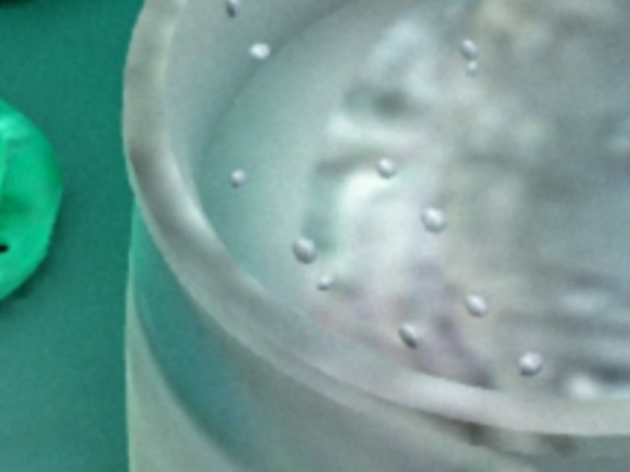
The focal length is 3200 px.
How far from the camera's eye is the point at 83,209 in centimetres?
41.0

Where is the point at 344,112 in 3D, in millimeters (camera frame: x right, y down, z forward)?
(3, -13, 335)

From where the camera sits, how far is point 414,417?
28.3 centimetres

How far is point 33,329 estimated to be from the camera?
0.396 m

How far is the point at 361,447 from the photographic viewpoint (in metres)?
0.291

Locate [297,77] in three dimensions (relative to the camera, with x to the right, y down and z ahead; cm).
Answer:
(-0.2, -1.7, 33.6)

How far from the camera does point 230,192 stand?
325mm

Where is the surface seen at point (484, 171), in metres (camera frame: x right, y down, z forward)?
(0.018, -0.007, 0.330)

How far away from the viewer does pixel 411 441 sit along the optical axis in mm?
288

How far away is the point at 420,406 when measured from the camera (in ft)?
0.925

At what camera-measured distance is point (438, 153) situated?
33.2cm

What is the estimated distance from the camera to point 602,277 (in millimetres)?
320
